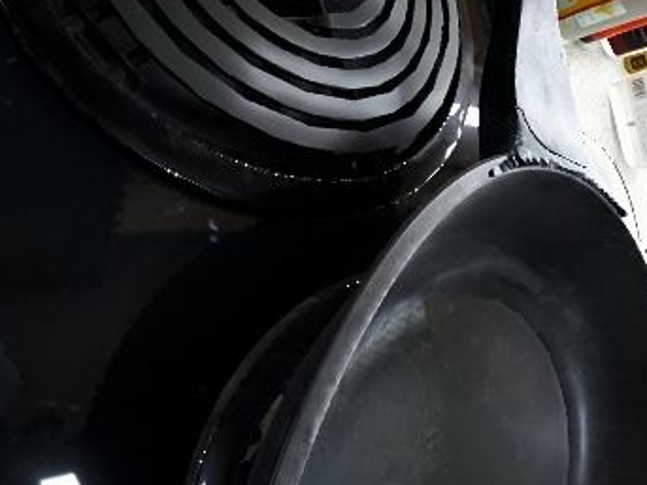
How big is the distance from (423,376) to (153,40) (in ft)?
0.472

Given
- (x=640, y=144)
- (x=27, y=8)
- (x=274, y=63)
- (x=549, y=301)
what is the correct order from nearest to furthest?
(x=27, y=8) → (x=274, y=63) → (x=549, y=301) → (x=640, y=144)

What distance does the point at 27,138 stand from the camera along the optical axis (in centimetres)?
12.3

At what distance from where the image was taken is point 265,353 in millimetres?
155

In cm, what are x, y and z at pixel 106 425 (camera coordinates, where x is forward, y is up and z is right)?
(12.7, -5.0, -5.9)

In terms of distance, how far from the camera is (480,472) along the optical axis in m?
0.196

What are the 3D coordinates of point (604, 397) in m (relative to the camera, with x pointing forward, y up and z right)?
(0.247, -0.080, 0.156)

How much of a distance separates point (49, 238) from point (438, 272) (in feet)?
0.436

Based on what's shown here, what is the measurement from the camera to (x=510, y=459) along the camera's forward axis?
0.690 feet

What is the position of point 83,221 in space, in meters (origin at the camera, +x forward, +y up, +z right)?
(0.131, 0.006, -0.065)

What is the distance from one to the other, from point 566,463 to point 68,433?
0.807ft

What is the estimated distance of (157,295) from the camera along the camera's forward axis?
5.60 inches

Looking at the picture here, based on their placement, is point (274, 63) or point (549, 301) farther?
point (549, 301)

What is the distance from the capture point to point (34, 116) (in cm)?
12.5

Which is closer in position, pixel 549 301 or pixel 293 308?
pixel 293 308

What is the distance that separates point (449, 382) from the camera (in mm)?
191

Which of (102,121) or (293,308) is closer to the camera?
(102,121)

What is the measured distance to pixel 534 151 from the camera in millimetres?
152

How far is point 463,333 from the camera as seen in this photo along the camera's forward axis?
0.200m

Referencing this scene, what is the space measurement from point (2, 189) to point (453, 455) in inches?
7.15

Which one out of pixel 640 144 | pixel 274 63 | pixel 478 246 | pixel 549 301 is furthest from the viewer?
pixel 640 144

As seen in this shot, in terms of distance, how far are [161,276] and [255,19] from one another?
8.7 cm

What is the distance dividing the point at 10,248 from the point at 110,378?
0.148ft
